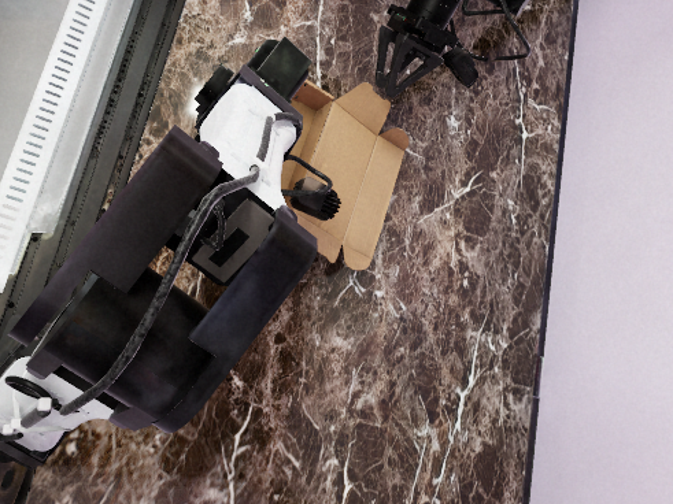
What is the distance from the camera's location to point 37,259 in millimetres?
583

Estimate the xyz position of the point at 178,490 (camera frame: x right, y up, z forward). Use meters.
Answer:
(-0.183, -0.277, 0.631)

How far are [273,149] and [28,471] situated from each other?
0.457 meters

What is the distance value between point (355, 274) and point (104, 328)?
0.569 meters

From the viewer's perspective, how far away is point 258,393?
0.695 metres

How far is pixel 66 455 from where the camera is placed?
1.885ft

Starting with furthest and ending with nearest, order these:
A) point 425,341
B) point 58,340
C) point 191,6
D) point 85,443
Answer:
point 425,341
point 191,6
point 85,443
point 58,340

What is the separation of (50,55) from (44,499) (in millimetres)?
494

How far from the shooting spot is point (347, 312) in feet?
2.549

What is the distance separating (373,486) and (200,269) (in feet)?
1.893

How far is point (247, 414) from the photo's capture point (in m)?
0.684

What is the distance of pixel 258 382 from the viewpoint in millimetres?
697

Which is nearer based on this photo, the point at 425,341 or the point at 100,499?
the point at 100,499

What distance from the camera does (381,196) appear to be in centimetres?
79.1

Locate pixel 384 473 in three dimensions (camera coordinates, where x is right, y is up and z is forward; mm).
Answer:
(64, -304, 774)

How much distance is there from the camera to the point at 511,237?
3.144 feet

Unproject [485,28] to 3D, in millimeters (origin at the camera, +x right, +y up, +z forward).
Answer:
(261, 395, 996)

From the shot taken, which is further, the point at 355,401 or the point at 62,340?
the point at 355,401

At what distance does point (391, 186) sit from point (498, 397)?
0.377 meters

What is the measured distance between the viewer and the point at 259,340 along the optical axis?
0.705 metres

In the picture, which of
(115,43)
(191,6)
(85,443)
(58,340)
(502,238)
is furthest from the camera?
(502,238)

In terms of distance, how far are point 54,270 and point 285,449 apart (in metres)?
0.359

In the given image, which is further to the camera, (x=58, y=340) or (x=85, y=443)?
(x=85, y=443)
